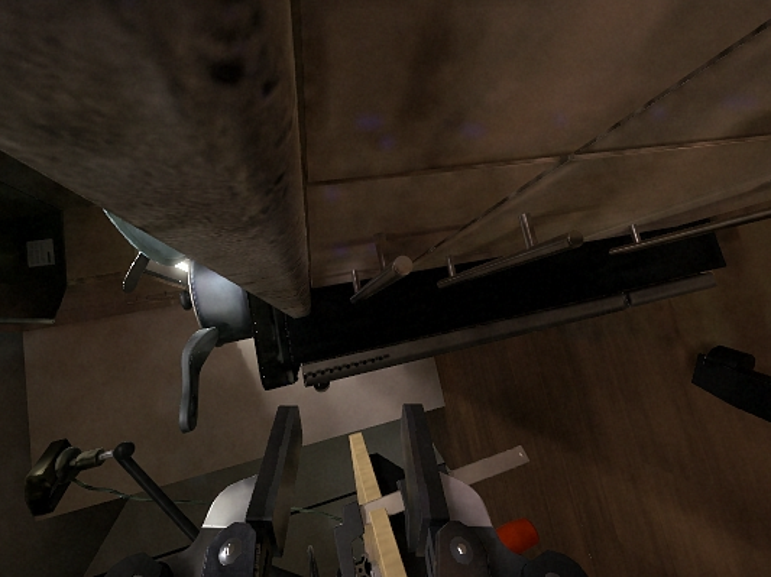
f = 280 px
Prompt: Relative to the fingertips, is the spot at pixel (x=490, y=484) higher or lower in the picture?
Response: lower

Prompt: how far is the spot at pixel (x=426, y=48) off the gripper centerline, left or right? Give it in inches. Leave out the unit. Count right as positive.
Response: 0.7

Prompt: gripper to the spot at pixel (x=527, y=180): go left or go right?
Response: right

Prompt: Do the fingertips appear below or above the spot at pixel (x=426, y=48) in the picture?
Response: below

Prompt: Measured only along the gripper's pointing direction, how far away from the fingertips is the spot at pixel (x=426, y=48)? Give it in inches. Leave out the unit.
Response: 0.2

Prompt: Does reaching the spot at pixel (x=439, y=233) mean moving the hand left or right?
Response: right

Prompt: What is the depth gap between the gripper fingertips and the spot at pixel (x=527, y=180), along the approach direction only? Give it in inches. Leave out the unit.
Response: 3.6

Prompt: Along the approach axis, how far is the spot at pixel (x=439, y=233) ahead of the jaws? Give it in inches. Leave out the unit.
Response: 6.2

